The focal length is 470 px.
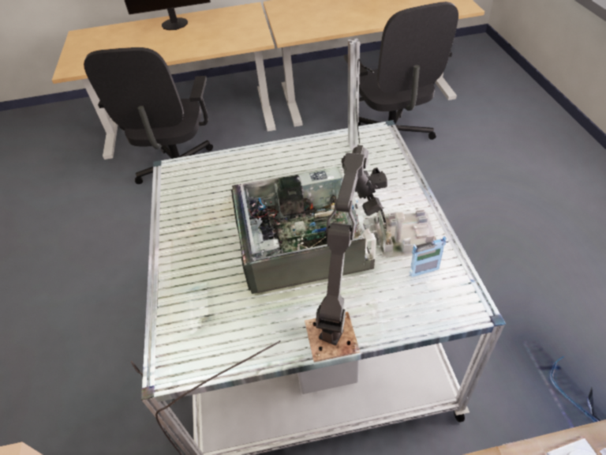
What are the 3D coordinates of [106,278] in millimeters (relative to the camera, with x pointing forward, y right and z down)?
(2885, -1203, 312)

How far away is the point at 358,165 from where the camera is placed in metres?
1.48

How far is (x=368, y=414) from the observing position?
6.791ft

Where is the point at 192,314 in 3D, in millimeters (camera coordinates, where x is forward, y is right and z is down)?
(1678, -395, 311)

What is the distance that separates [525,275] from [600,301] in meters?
0.39

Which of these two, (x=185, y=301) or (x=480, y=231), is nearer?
(x=185, y=301)

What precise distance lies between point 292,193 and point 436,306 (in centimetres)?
68.3

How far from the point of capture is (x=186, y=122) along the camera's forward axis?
3.12m

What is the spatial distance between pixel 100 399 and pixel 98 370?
0.539 feet

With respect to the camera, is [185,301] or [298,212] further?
[298,212]

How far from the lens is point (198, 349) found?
1.58m

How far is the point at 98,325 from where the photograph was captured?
2.66 metres

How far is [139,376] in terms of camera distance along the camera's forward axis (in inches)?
95.73

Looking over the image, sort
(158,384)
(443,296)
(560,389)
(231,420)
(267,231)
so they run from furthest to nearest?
(560,389) → (231,420) → (267,231) → (443,296) → (158,384)

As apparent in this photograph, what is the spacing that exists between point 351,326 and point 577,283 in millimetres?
1711

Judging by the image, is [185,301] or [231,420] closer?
[185,301]

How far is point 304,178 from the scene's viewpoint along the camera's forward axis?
186.7cm

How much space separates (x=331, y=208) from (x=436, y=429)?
44.68 inches

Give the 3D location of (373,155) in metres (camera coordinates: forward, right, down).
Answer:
(2.201, 0.330, -0.338)

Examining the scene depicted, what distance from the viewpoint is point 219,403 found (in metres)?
2.15

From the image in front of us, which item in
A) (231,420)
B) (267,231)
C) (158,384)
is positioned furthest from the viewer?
(231,420)

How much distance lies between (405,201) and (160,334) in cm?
110.0

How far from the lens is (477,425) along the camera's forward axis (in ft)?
7.04
